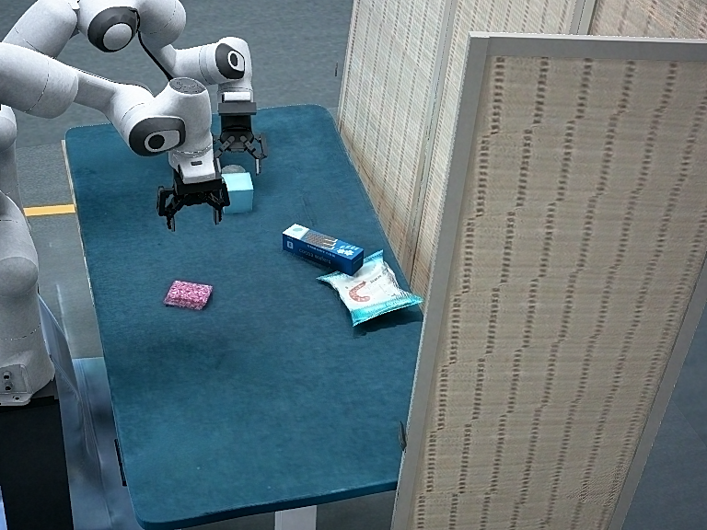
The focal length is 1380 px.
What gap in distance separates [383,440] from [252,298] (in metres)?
0.52

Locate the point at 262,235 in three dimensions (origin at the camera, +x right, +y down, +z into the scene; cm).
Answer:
(-21.6, -7.1, 327.2)

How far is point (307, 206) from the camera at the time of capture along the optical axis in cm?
337.4

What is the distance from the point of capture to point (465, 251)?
92.11 inches

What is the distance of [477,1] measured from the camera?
2.96 meters

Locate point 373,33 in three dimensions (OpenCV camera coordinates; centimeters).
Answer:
(5.0, -58.3, 346.6)

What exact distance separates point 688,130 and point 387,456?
0.90 m

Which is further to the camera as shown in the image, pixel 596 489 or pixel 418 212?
pixel 418 212

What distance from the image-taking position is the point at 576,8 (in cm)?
261.2

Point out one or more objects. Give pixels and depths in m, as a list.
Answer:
- blue cookie box [346,253]: 3.118 m

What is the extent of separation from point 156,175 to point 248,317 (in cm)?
60.5

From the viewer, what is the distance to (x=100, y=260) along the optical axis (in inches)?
124.55

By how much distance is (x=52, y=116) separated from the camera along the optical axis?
8.178 feet

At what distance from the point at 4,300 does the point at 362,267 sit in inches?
34.42

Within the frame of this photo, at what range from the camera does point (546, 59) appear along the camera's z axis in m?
2.14

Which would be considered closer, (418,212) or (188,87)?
(188,87)

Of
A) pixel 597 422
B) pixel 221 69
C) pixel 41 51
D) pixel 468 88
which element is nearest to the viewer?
pixel 468 88

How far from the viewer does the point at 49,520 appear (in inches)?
118.07
